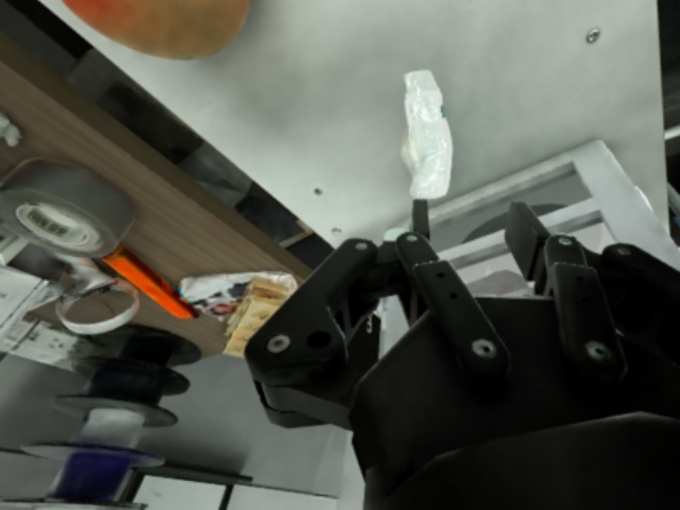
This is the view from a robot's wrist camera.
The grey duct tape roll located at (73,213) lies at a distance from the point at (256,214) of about 18.4 inches.
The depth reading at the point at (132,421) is 27.7 inches.
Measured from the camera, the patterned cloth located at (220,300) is 24.5 inches away.
